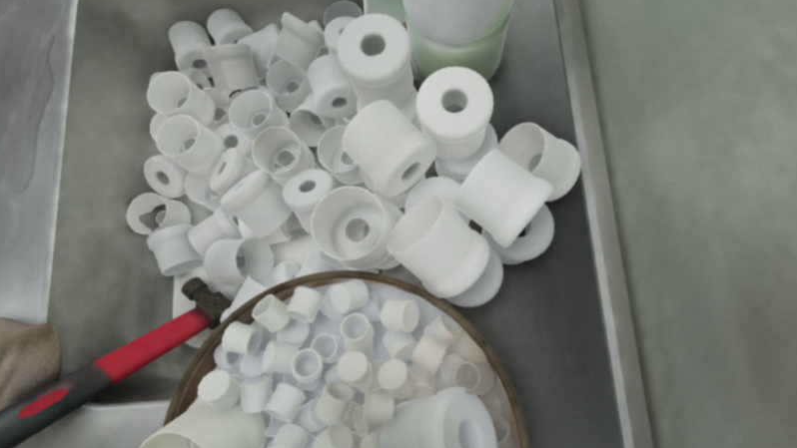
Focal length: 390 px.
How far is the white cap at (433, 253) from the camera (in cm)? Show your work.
Real size ≈ 5.1 cm
Endpoints: (414, 274), (465, 221)
Apparent size = √((465 − 414)² + (274 − 221)²) = 74 px
Distance from the camera = focal length × real size / apparent size = 390 × 5.1 / 74 = 26.9 cm
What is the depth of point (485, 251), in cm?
27.8
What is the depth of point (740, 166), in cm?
21.6
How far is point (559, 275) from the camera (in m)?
0.37
